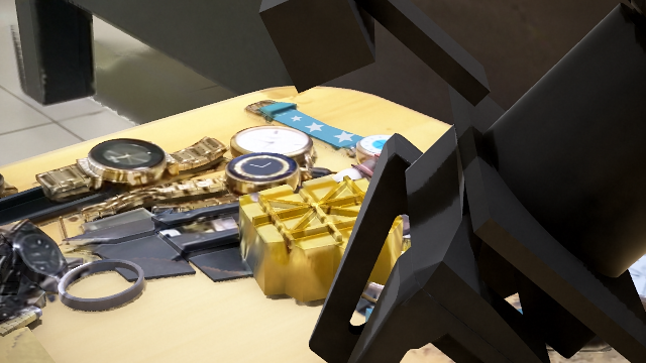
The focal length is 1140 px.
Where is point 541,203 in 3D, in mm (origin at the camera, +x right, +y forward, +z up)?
(59, 307, -6)

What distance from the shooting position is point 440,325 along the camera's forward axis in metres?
0.296

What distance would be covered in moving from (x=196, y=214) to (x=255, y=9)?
594 mm

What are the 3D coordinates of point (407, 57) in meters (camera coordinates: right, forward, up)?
(0.055, 0.748, 0.081)

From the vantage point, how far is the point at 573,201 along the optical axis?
11.96 inches

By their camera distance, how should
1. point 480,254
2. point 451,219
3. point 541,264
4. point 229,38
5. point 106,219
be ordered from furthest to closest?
point 229,38 > point 106,219 > point 480,254 > point 451,219 > point 541,264

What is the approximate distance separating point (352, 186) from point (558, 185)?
19.1cm

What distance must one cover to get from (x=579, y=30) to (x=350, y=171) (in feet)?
0.603

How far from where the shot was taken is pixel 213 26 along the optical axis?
113.4 cm

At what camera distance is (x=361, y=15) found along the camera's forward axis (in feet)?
0.993

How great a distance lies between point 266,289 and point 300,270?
0.059ft

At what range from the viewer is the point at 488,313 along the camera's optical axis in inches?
11.61

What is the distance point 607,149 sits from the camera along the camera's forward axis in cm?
29.9

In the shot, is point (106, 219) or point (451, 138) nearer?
point (451, 138)

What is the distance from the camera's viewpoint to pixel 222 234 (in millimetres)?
495

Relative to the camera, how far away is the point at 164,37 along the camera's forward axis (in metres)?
1.208
